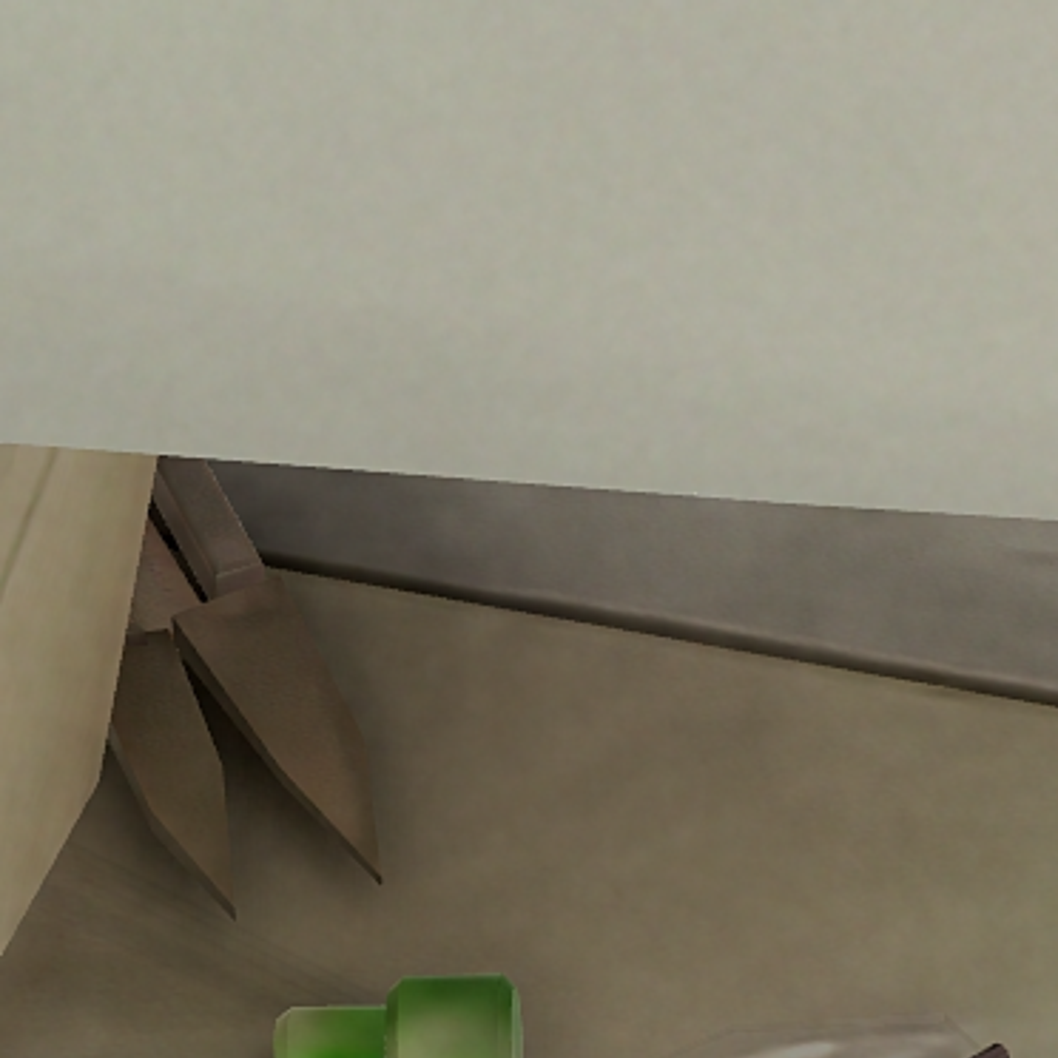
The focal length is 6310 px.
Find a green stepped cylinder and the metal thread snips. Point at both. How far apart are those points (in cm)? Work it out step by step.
Green stepped cylinder: pixel (445, 1019), depth ≈ 61.2 cm
Metal thread snips: pixel (325, 740), depth ≈ 65.9 cm
Difference in the image plane ≈ 3.2 cm
Depth difference = 65.9 - 61.2 = 4.7 cm
Total distance = √(difference in the image plane² + depth difference²) = √(3.2² + 4.7²) = 5.7 cm
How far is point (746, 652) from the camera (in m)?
0.677
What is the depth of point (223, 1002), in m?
0.634
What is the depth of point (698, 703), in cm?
67.0
